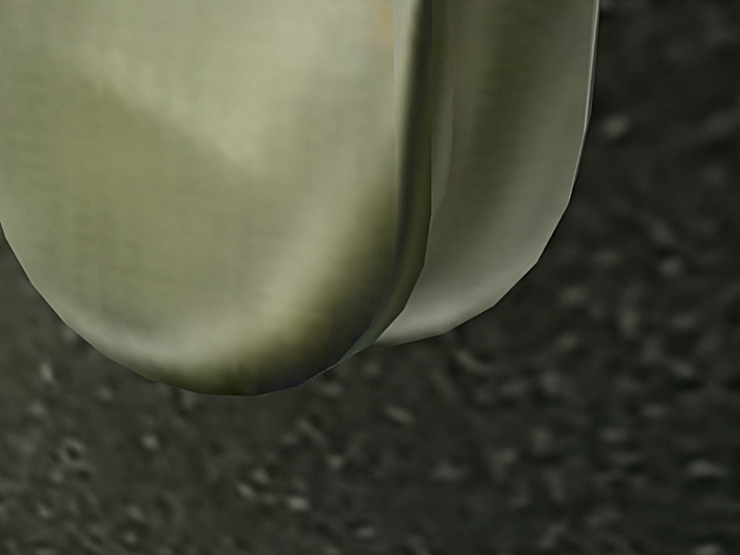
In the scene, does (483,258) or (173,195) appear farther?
(483,258)

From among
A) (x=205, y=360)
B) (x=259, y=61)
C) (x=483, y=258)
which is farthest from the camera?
(x=483, y=258)

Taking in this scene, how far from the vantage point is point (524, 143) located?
135 millimetres

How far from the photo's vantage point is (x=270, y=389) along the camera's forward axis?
0.397 ft

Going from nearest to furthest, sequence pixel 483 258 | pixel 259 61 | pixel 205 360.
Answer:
1. pixel 259 61
2. pixel 205 360
3. pixel 483 258

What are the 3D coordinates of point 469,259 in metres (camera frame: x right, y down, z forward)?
(0.017, -0.003, 0.146)

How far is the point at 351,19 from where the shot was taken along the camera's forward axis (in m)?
0.095

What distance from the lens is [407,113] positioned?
0.332ft

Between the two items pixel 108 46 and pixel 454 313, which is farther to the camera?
pixel 454 313

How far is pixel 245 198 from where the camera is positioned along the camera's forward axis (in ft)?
0.359

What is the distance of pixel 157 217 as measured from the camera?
11.5 centimetres

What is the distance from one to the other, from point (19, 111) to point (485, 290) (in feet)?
0.266

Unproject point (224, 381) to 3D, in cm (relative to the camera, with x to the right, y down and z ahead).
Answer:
(-2.2, 1.5, 12.3)

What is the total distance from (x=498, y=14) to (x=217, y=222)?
2.11 inches

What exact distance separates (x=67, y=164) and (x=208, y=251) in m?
0.023

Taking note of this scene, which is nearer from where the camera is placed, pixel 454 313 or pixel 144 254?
pixel 144 254

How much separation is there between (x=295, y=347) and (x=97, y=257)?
0.032m

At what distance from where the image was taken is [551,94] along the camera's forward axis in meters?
0.132

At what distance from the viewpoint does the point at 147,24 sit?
103 millimetres

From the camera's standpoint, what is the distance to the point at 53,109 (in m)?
0.113

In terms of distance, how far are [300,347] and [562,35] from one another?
62 mm

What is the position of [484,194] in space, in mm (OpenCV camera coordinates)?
(19, -14, 139)

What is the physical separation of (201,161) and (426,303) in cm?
5.8
